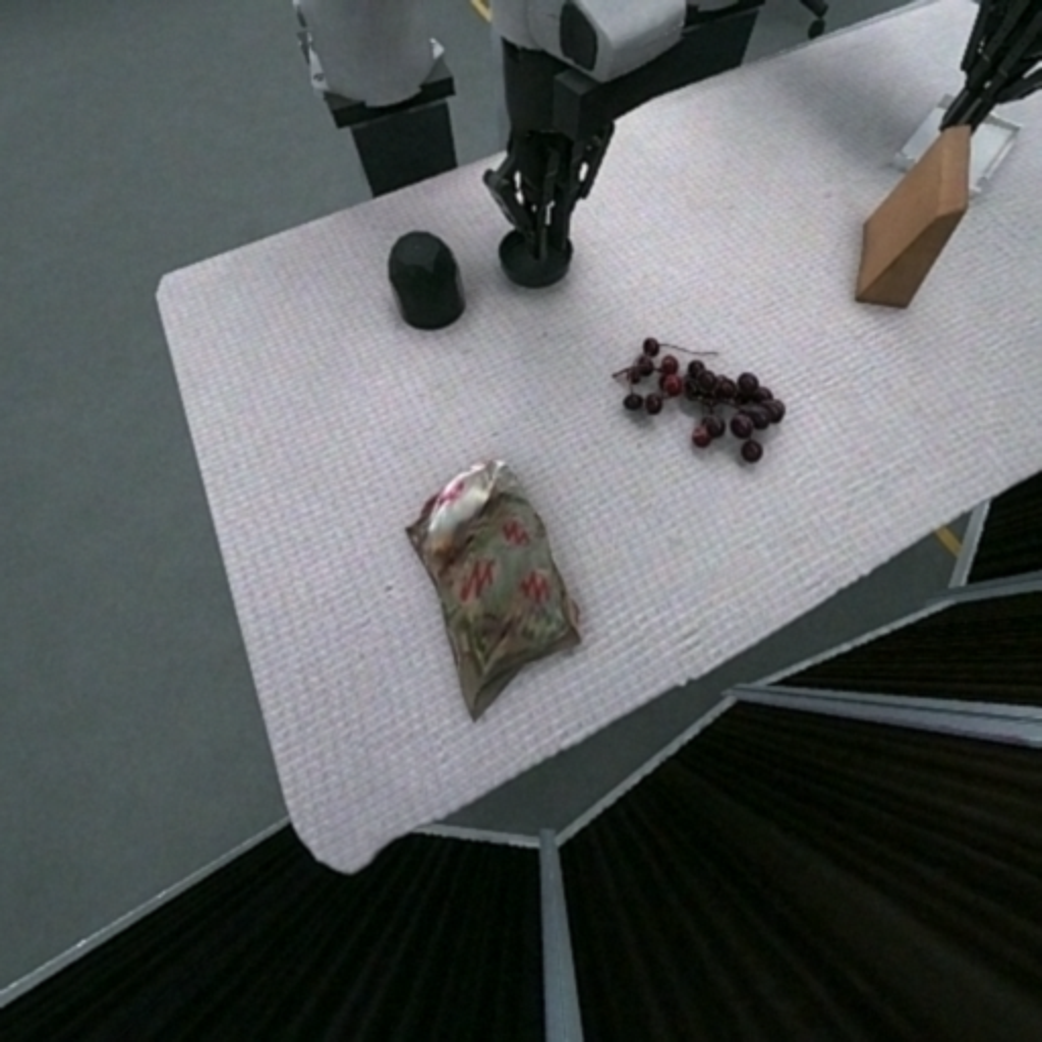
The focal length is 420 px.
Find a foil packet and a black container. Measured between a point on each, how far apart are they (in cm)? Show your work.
Foil packet: at (481, 574), depth ≈ 32.5 cm
Black container: at (426, 294), depth ≈ 40.4 cm
Gap in the image plane ≈ 26.8 cm
Depth gap = 40.4 - 32.5 = 7.9 cm
Straight-line distance = √(gap in the image plane² + depth gap²) = √(26.8² + 7.9²) = 27.9 cm
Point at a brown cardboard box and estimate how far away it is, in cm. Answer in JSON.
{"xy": [890, 241], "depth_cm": 41.3}
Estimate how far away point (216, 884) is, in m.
0.57
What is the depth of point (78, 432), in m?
1.22
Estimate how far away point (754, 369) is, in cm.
41.7
